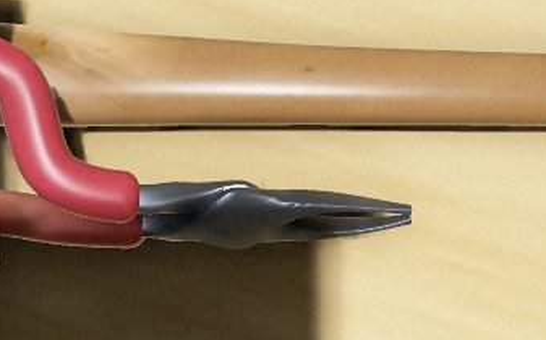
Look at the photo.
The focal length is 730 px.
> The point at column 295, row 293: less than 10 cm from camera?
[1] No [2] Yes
1
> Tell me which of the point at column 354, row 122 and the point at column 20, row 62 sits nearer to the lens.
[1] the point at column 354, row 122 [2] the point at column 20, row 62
2
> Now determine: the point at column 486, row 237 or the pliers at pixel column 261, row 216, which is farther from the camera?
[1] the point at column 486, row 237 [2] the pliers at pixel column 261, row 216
1
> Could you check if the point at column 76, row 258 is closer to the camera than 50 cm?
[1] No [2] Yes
2
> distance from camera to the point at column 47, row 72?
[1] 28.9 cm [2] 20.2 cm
2
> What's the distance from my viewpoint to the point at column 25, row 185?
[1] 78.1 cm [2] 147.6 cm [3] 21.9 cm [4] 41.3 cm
3
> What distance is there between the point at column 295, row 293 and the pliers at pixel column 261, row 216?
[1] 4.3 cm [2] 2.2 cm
1
